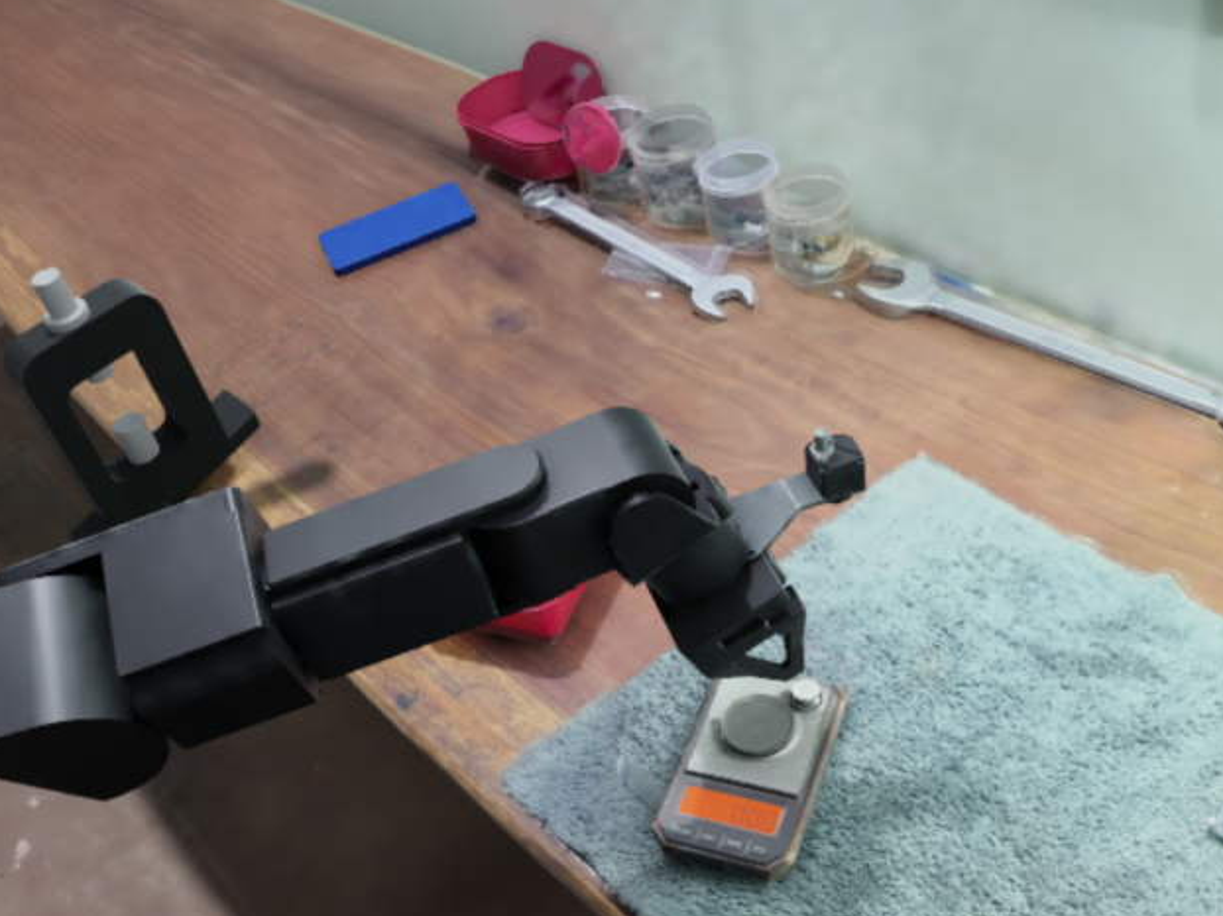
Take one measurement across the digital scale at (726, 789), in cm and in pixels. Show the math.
Actual size ≈ 8.8 cm
Opposite edges: (684, 747), (819, 791)
Size in pixels = √((819 − 684)² + (791 − 747)²) = 142 px
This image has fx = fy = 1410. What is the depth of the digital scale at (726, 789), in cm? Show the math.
Depth = focal length × actual size ÷ size in pixels = 1410 × 8.8 ÷ 142 = 87.4 cm
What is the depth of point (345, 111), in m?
1.616
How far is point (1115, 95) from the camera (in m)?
0.941
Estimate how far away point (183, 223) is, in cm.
152.1
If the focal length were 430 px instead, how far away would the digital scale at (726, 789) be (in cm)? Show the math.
Depth = focal length × actual size ÷ size in pixels = 430 × 8.8 ÷ 142 = 26.6 cm
